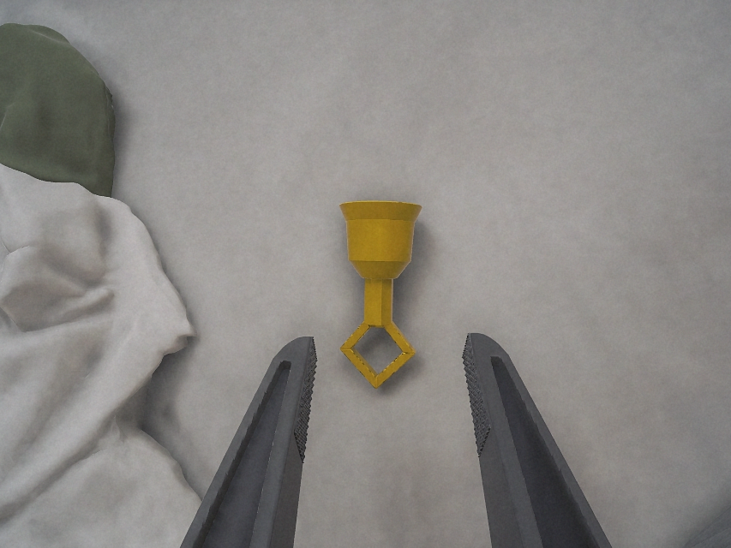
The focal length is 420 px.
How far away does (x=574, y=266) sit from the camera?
0.139 m

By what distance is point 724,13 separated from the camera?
13.7cm

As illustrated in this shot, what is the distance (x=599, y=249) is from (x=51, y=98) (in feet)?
0.690

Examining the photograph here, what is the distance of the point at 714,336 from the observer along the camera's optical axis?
128 mm

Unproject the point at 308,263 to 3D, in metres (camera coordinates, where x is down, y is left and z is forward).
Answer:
(-0.004, 0.021, 0.159)

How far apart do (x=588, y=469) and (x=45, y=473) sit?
167 mm

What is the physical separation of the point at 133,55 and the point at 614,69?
0.644ft

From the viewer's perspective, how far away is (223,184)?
0.172 m

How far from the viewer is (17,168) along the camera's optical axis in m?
0.155

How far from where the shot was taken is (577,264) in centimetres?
13.9

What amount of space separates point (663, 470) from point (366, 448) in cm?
9.3

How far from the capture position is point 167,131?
0.182 meters

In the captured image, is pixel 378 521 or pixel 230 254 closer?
pixel 378 521

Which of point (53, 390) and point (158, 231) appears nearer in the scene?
point (53, 390)

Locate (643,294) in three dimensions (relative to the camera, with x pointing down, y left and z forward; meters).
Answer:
(0.007, -0.090, 0.133)

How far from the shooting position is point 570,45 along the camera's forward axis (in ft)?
0.484

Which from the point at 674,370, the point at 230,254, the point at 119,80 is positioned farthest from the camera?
the point at 119,80
